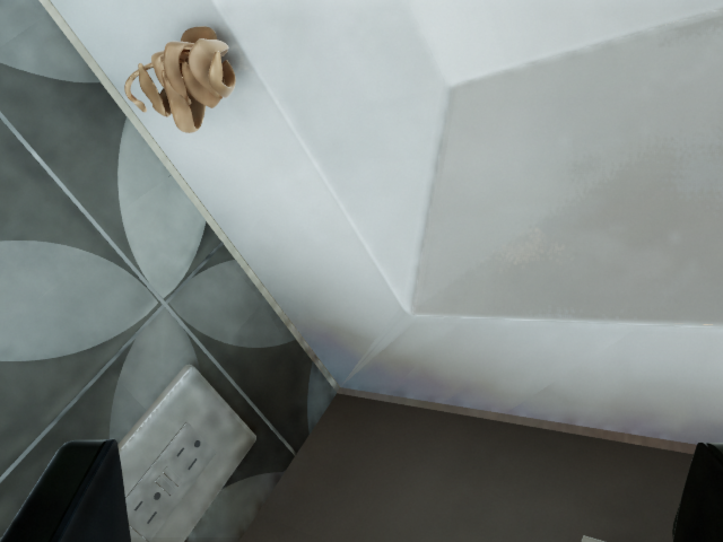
From where the picture was taken, the point at (327, 203) is about 344 mm away.
The photo places the tan clip seen at (186, 68) at a depth of 279 mm.
The camera sees the point at (64, 453) at a depth of 83 mm.
The z-distance from the camera to the point at (383, 104) is 360 mm.
In this image, the depth of the point at (471, 392) is roughly 406 mm.
The point at (305, 494) appears at a camera distance of 439 mm.
In this image, the depth of the point at (235, 307) is roughly 436 mm.
